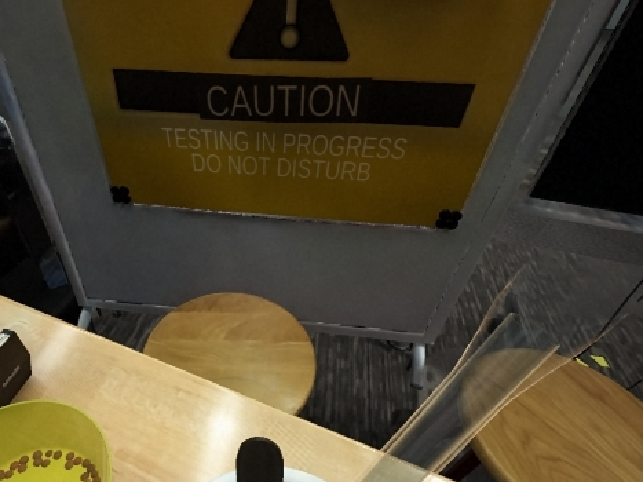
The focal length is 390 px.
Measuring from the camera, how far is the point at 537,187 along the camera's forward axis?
1044mm

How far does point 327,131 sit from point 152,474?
773 mm

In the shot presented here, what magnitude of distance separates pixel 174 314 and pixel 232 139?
423mm

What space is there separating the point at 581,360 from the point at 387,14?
1.565 metres

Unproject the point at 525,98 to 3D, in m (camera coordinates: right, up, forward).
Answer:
(0.377, 0.270, 0.875)

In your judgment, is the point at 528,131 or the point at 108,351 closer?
the point at 108,351

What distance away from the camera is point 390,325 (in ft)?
4.208

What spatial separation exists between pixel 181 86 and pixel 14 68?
15.06 inches

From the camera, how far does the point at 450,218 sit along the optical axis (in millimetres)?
1025

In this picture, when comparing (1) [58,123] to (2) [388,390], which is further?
(2) [388,390]

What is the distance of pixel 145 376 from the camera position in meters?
0.296

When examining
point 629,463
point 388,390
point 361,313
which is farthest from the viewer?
point 388,390

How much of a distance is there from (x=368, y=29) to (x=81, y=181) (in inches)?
30.24

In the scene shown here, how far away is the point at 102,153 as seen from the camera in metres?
0.897

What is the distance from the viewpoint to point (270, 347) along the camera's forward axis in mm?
720

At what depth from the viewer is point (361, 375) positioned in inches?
57.91

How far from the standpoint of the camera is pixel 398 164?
94.6 cm

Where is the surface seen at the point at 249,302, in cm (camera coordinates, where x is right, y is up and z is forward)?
(-15.9, -13.4, 80.4)

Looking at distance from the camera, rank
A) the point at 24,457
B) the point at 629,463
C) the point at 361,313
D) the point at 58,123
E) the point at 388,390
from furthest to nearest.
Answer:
the point at 388,390 > the point at 361,313 > the point at 58,123 > the point at 629,463 > the point at 24,457

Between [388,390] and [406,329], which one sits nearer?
[406,329]

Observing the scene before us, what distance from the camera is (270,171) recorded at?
0.943 m

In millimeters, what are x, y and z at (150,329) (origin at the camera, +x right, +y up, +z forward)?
(-706, -367, 1454)

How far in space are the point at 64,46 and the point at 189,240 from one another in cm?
54.0
